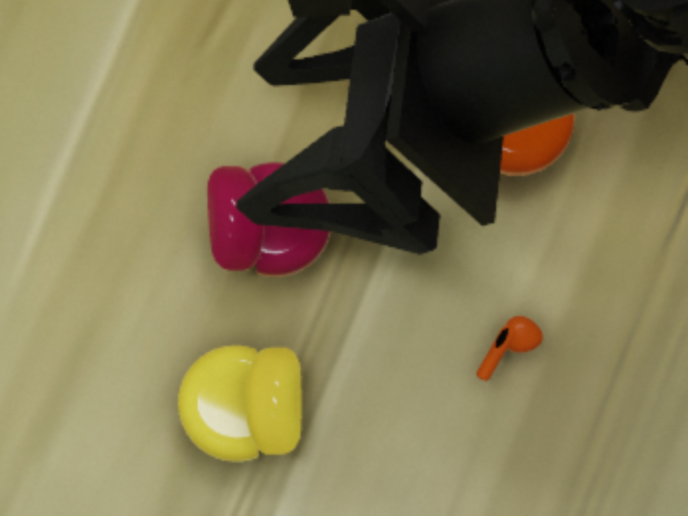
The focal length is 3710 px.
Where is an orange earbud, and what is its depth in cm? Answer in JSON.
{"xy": [528, 339], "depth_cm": 159.1}
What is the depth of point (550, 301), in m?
1.604
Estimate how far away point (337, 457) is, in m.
1.601
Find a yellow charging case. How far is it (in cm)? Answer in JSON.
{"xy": [218, 390], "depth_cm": 158.8}
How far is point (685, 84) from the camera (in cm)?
161.6
